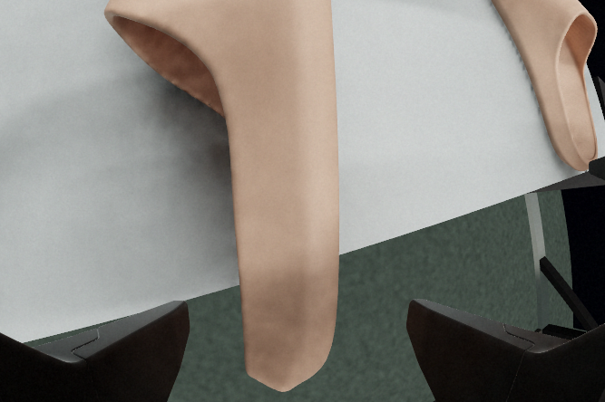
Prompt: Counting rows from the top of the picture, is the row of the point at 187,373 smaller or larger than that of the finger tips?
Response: larger

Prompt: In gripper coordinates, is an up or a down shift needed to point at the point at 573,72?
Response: up

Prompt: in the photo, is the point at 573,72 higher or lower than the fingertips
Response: higher

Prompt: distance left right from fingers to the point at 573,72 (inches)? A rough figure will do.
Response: right 12

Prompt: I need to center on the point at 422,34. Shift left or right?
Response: right

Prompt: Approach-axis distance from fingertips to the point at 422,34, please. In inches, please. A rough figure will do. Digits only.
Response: 5

